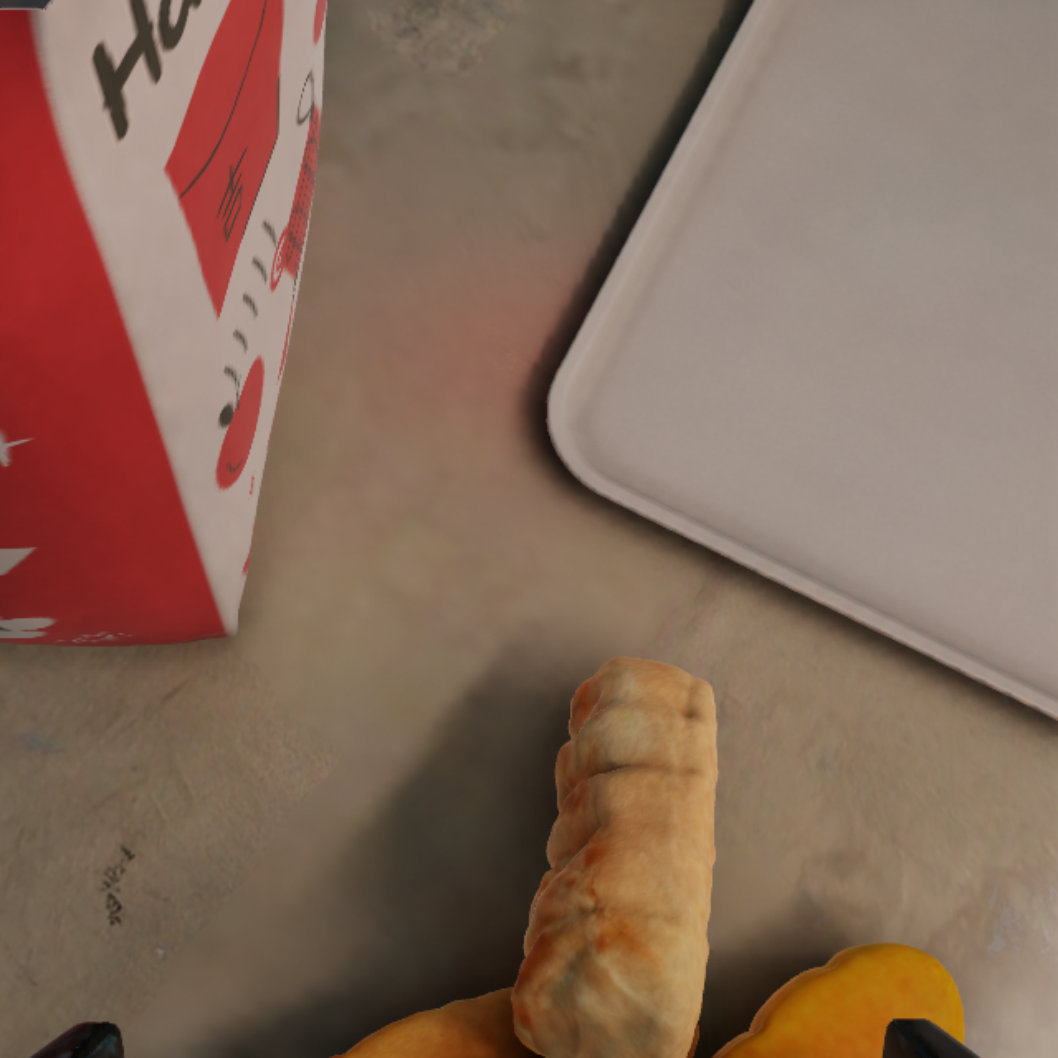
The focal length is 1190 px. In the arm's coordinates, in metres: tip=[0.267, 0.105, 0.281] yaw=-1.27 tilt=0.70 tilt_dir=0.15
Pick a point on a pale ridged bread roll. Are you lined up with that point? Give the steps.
Pale ridged bread roll: at (612, 994)
Going straight down, the gripper lands at: (397, 991)
Offset right in the image ≈ 0.044 m
Offset up in the image ≈ 0.001 m
Image right, in the arm's axes = (cos(yaw), sin(yaw)) = (cos(-1.27), sin(-1.27)) = (0.296, -0.955)
Image up, in the arm's axes = (-sin(yaw), cos(yaw)) = (0.955, 0.296)
Move = offset right * image right + offset up * image up = 0.044 * (0.296, -0.955) + 0.001 * (0.955, 0.296) = (0.014, -0.042) m
Goal = tip + move = (0.267, 0.105) + (0.014, -0.042) = (0.281, 0.063) m
Distance to move = sqrt(0.014^2 + (-0.042)^2) = 0.044 m
Lined up (within 0.02 m)? 0.044 >= 0.02, so no
